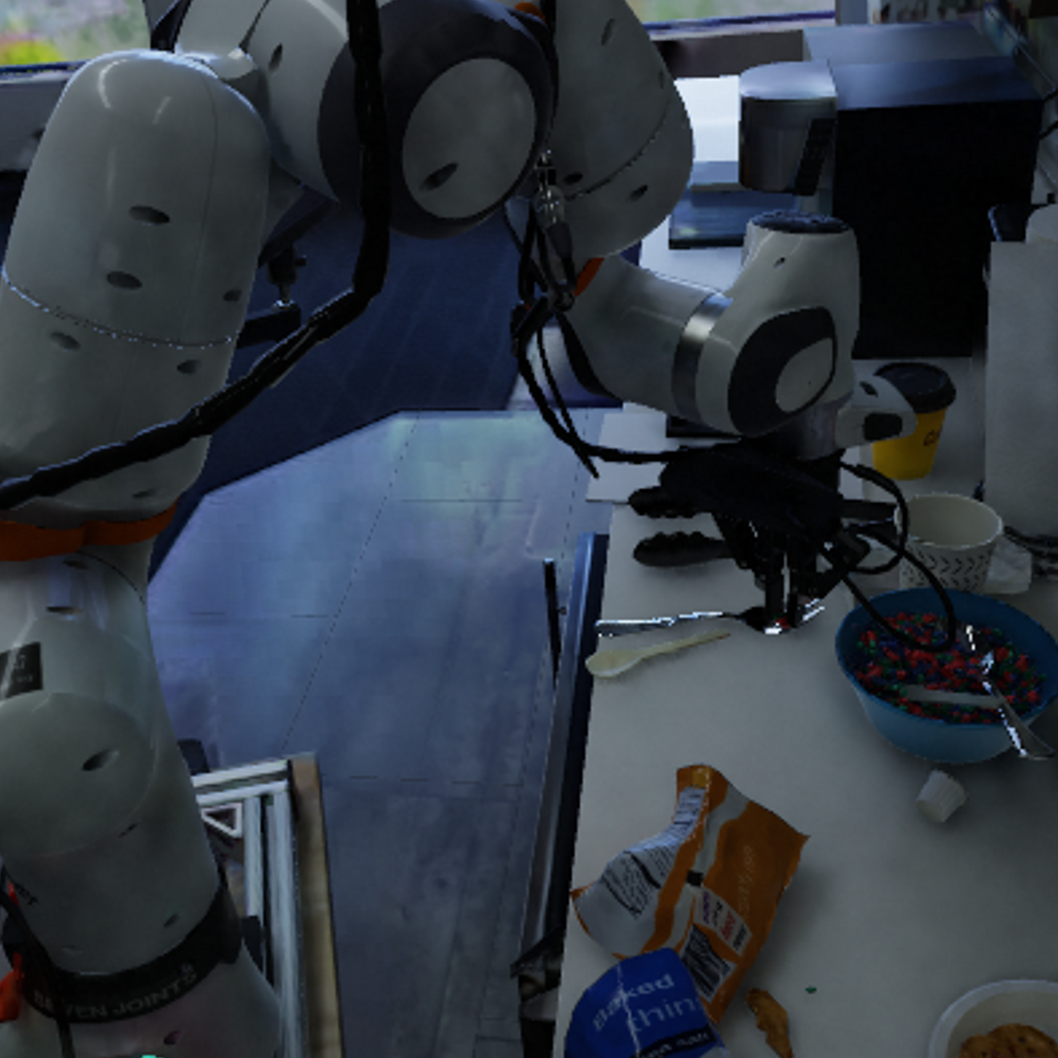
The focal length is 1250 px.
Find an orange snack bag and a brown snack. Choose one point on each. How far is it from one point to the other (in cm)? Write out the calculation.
Orange snack bag: at (694, 879), depth ≈ 85.8 cm
Brown snack: at (1048, 1051), depth ≈ 78.3 cm
Offset across the image ≈ 22.3 cm
Depth offset = 85.8 - 78.3 = 7.5 cm
Distance = √(offset across the image² + depth offset²) = √(22.3² + 7.5²) = 23.5 cm
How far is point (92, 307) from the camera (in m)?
0.525
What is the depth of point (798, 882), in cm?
92.1
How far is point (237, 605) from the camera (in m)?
2.771
